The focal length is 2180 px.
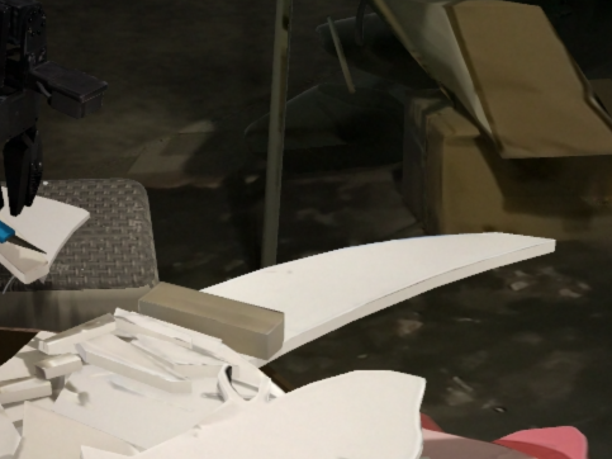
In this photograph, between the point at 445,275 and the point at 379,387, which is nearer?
the point at 379,387

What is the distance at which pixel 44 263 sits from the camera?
2.51 metres

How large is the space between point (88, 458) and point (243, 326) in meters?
0.33

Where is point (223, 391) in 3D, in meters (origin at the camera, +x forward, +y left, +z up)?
(2.194, 0.083, -0.162)

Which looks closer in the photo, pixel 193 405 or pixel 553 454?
pixel 193 405

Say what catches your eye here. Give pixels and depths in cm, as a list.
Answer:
- long white curved board (409, 263): 257.0 cm

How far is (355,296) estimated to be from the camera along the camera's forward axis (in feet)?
8.16

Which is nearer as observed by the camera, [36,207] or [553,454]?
[36,207]

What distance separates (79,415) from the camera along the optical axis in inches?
85.73

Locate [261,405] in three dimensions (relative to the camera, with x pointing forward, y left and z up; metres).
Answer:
(2.172, 0.044, -0.175)

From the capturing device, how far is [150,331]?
2.31m

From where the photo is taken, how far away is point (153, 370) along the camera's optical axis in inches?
87.66

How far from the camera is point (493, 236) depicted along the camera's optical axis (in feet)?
8.67

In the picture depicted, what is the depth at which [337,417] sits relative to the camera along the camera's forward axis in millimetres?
2165

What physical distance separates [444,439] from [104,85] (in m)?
0.86

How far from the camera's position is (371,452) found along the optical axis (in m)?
2.12

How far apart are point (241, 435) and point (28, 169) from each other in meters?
0.47

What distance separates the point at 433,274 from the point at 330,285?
0.13 m
